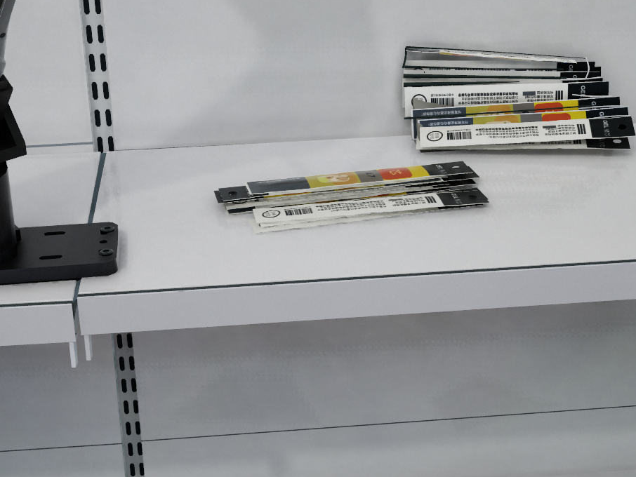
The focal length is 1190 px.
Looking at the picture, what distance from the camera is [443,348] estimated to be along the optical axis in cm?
116.3

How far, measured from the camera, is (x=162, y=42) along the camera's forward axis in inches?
39.62

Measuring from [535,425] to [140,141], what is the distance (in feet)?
1.63

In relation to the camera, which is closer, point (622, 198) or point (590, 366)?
point (622, 198)

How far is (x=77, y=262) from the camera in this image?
80.8 centimetres

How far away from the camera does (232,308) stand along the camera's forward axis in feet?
2.62

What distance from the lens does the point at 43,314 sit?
782mm

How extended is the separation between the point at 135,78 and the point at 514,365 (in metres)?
0.47

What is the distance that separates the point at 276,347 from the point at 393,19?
33.2 cm

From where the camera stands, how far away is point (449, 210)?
0.90 m

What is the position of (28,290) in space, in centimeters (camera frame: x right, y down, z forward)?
(-19.4, 3.5, 80.0)

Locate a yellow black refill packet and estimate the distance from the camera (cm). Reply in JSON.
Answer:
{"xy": [330, 182], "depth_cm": 92.0}

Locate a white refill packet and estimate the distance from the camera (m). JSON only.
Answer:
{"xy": [330, 210], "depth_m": 0.892}

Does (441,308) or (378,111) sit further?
(378,111)

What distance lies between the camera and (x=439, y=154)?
1013mm

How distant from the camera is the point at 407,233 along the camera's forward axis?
2.846ft

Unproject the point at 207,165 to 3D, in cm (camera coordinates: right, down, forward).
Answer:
(-9.3, -6.1, 100.0)

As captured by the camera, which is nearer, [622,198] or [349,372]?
[622,198]

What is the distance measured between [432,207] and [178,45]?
26.9 centimetres
